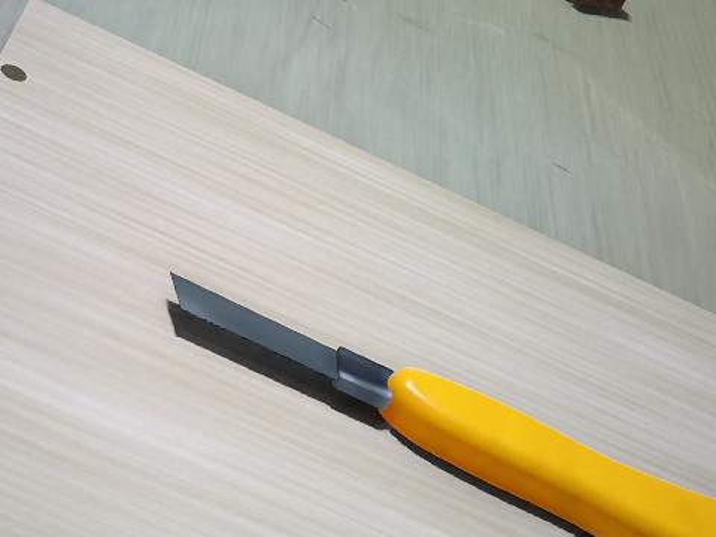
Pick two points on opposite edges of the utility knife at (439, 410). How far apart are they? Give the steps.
True size ≈ 2.4 cm
Endpoints: (422, 448), (453, 381)
Size in pixels = √((453 - 422)² + (448 - 381)²) = 74 px
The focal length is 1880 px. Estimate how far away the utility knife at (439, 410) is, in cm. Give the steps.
Depth = focal length × true size / size in pixels = 1880 × 2.4 / 74 = 61.0 cm
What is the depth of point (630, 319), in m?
0.708
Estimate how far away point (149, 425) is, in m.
0.541
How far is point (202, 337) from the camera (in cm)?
58.4
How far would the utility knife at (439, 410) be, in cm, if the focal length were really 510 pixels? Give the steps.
Depth = focal length × true size / size in pixels = 510 × 2.4 / 74 = 16.5 cm
